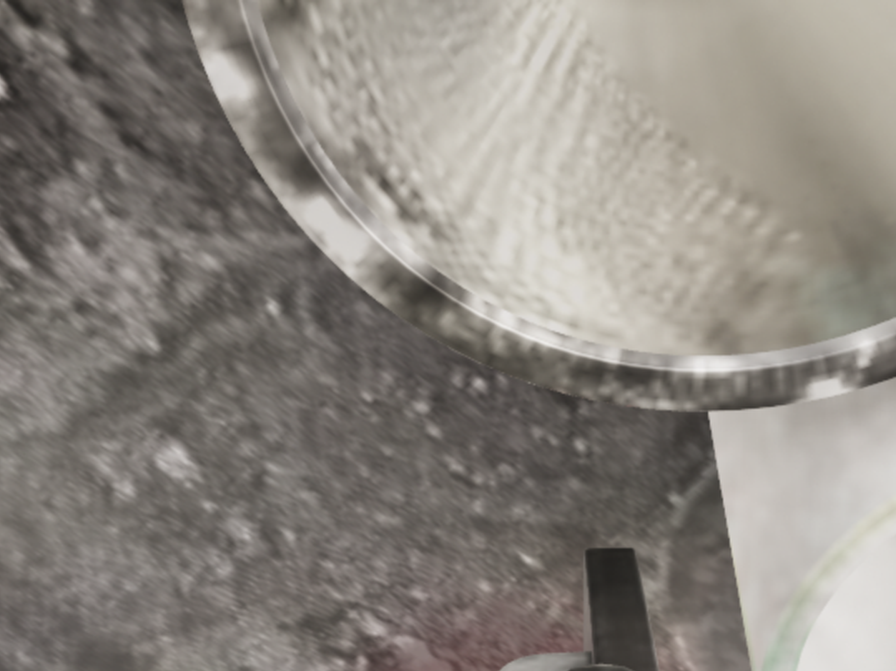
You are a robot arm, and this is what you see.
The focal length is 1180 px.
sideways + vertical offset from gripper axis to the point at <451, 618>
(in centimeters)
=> left 5.3 cm and down 4.7 cm
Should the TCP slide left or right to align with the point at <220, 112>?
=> left
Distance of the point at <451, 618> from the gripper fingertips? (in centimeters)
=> ~11.5 cm
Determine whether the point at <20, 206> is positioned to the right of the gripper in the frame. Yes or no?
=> no
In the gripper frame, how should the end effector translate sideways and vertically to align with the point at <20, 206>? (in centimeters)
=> left 12.9 cm and up 4.9 cm
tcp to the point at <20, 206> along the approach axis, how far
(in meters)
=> ~0.064 m
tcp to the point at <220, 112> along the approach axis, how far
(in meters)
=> ~0.059 m
